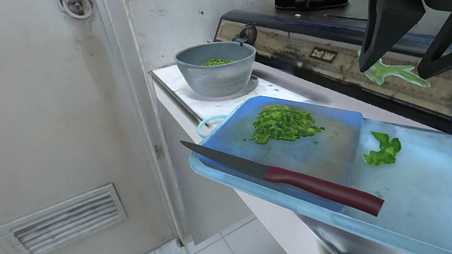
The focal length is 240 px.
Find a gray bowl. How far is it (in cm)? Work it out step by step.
Location: (233, 78)
Endpoints: (179, 69), (252, 69)
Apparent size = 252 − 179 = 73 px
True size ≈ 13.7 cm
Depth = focal length × true size / apparent size = 240 × 13.7 / 73 = 45.0 cm
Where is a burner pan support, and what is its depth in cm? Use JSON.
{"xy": [331, 0], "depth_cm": 56.1}
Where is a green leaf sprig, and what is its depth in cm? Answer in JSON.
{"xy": [384, 71], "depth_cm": 19.9}
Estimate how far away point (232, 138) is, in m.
0.301
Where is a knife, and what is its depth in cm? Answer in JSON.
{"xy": [366, 199], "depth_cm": 19.5}
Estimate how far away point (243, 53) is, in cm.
52.1
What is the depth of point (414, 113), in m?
0.294
